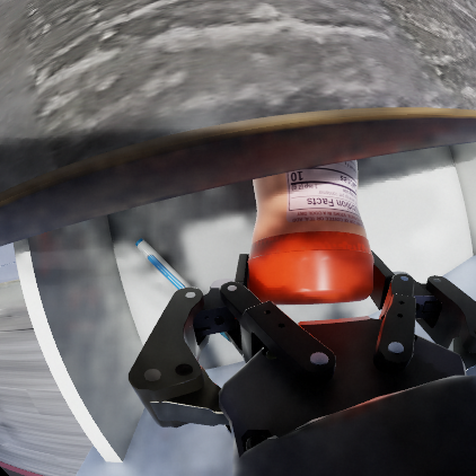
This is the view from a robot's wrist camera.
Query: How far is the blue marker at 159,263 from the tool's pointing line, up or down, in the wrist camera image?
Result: The up/down move of the end effector in its own frame that lines it up with the blue marker at 159,263 is 1.5 centimetres down.
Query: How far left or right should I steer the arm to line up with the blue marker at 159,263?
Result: The off-center distance of the blue marker at 159,263 from the gripper centerline is 11.3 centimetres left.
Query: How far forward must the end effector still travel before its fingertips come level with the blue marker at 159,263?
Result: To be level with the blue marker at 159,263, the gripper must still advance 2.5 centimetres.
